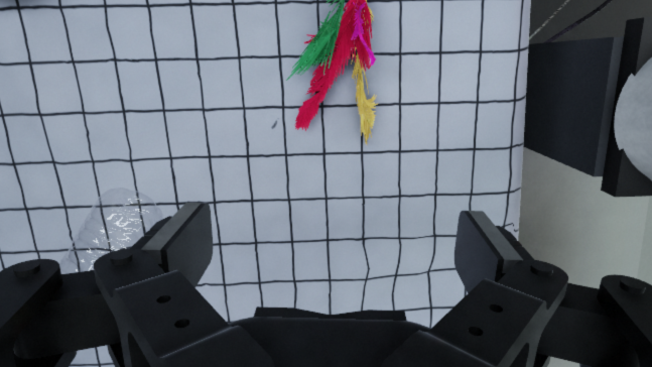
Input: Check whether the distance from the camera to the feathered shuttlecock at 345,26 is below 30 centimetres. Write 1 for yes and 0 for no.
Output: 0
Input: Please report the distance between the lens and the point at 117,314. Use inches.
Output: 3 inches
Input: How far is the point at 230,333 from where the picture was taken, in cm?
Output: 7 centimetres
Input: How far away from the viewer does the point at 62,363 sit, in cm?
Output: 10 centimetres
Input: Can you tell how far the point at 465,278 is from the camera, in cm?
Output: 14 centimetres
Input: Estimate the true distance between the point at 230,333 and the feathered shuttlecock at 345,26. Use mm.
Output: 346 millimetres
